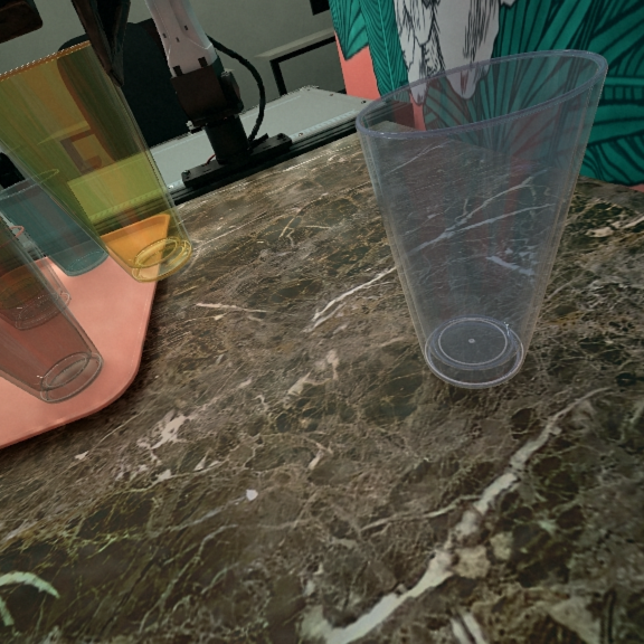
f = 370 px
Q1. What's the grasp width for the tall yellow glass at x=103, y=166? Tell me briefly.
A1. The tall yellow glass at x=103, y=166 measures 0.073 m across.

Q2. The tall yellow glass at x=103, y=166 — depth? Use a full sentence.
A2. Seen from the camera, the tall yellow glass at x=103, y=166 lies at a depth of 0.222 m.

